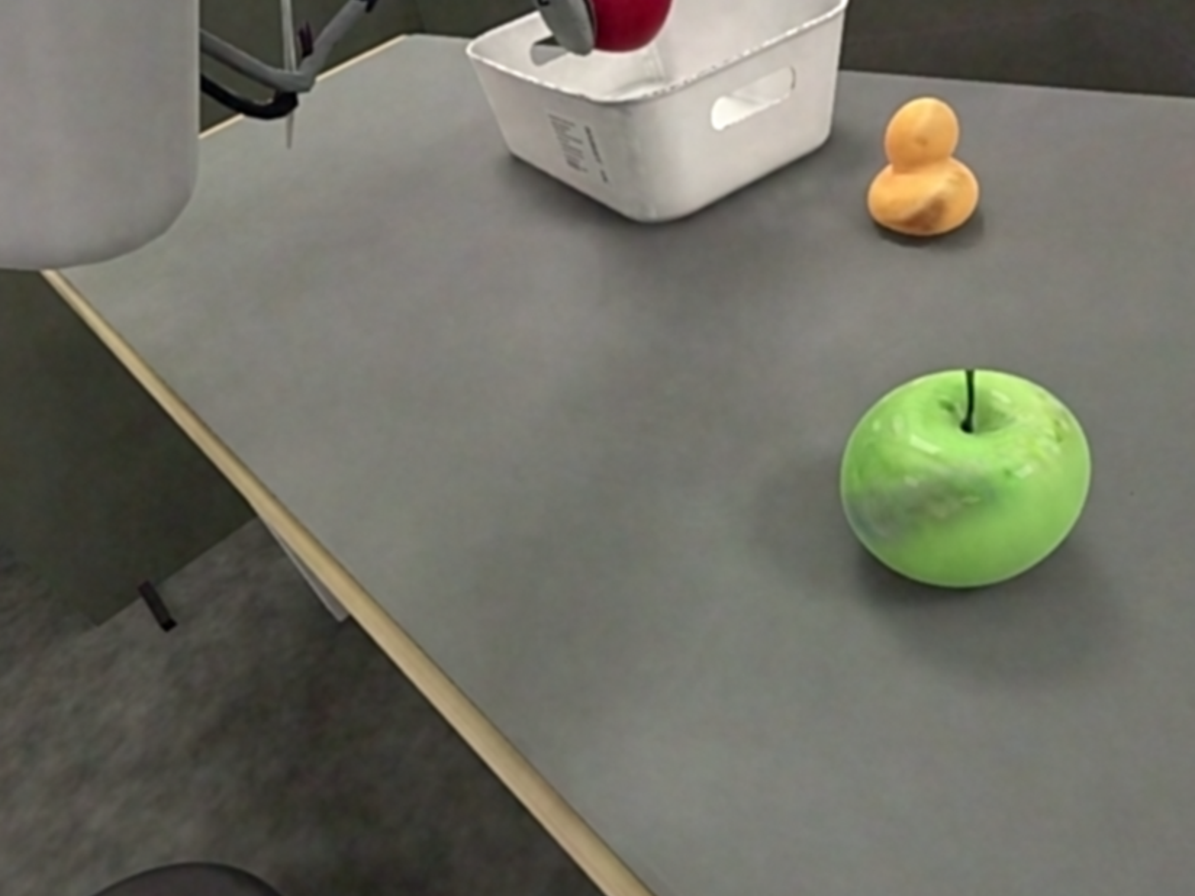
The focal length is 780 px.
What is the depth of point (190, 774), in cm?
126.0
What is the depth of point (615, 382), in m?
0.443
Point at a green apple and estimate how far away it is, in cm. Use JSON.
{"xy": [960, 487], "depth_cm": 25.7}
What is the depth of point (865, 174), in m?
0.543
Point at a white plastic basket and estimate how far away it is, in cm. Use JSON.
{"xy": [660, 152], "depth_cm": 51.7}
